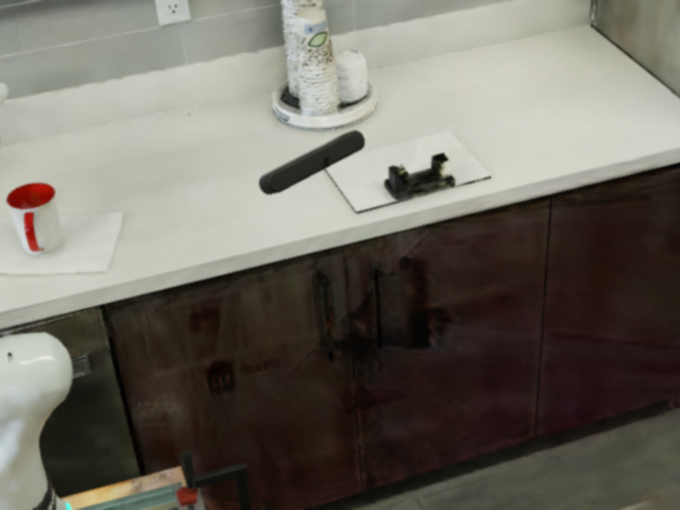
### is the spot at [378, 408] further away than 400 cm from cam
no

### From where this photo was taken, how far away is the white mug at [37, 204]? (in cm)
209 cm

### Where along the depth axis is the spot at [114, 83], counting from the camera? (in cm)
242 cm

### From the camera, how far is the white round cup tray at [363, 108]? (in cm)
239 cm

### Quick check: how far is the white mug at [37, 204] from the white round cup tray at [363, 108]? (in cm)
73 cm

